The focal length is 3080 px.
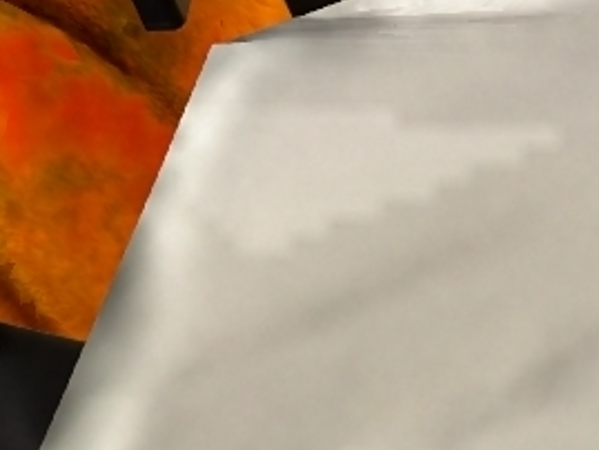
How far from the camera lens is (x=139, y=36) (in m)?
0.557

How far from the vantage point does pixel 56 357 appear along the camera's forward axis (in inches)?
16.31

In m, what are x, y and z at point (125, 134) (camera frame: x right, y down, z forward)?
(-0.031, -0.016, 0.548)

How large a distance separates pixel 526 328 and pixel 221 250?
0.024 m

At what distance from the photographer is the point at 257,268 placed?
0.232 meters

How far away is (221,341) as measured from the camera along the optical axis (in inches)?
9.07

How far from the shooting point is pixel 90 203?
21.38 inches

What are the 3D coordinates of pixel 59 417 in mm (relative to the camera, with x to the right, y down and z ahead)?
(-18, 14, 230)

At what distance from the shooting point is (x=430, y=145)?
0.234m

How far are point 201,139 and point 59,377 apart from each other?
18.0 centimetres

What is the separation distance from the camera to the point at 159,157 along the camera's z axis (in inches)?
21.68

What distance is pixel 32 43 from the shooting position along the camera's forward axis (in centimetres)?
54.7

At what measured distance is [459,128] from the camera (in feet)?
0.767

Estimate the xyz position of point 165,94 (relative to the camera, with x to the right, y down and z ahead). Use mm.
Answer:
(-24, -23, 556)
